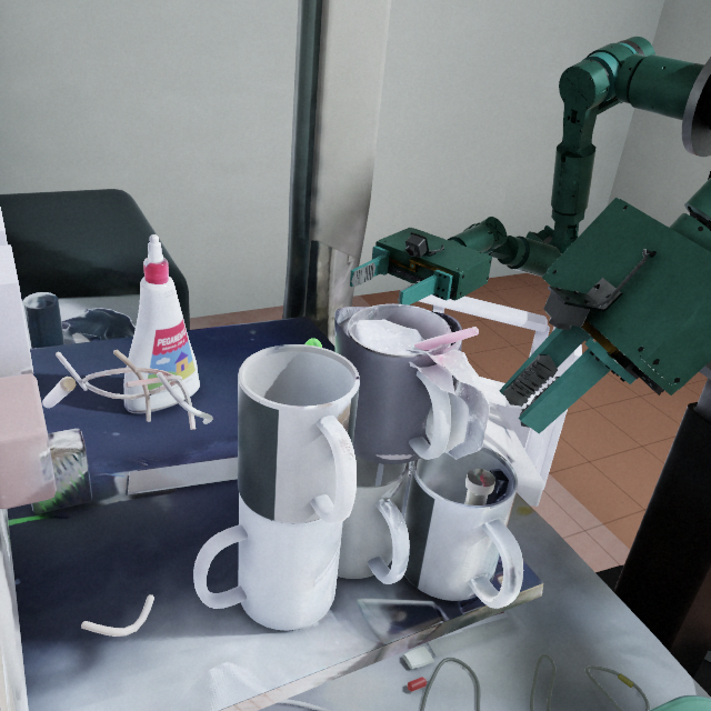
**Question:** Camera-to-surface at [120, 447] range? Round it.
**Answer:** 71 cm

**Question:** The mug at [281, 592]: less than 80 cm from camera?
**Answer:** yes

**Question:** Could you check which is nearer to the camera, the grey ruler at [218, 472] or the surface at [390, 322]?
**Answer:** the surface at [390, 322]

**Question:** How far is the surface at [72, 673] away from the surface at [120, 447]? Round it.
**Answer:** 26 cm

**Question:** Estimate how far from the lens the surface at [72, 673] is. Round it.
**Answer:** 49 cm

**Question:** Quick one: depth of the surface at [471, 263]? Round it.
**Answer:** 99 cm

